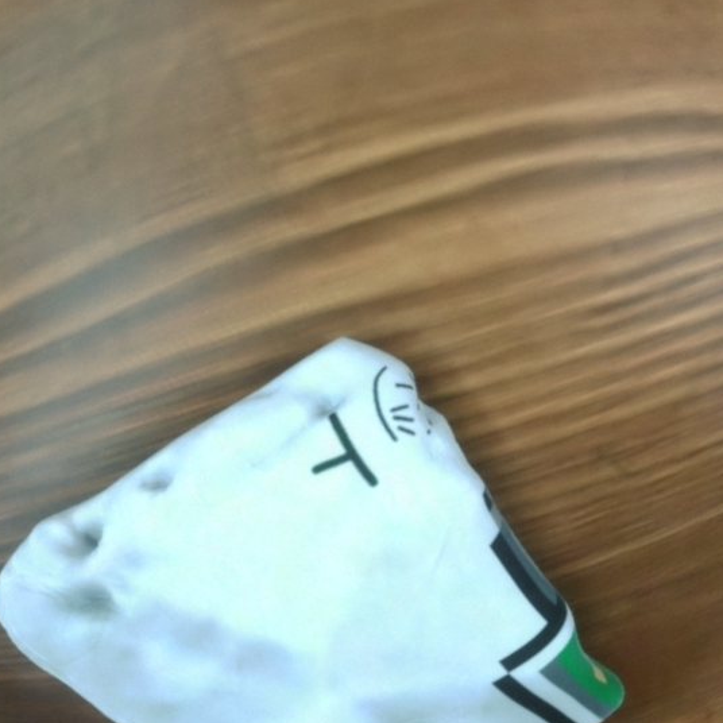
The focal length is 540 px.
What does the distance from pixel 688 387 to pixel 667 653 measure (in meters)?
0.118

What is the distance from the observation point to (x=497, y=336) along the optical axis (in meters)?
0.149

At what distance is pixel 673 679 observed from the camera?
183 millimetres

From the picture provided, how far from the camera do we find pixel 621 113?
5.34 inches

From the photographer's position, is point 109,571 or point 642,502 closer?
point 109,571

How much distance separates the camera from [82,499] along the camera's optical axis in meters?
0.157

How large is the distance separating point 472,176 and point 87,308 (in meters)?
0.116

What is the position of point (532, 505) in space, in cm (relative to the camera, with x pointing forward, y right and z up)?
(16.1, 5.4, -4.5)

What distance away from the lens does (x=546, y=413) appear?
0.506 ft

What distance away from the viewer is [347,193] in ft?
0.460

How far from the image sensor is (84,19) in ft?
0.412

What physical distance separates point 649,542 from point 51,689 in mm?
251

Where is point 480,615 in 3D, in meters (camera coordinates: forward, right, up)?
(0.128, 0.032, -0.066)

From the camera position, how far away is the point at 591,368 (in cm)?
15.2

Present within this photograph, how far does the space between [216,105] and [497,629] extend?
0.161 metres

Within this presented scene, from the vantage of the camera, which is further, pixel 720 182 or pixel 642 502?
pixel 642 502
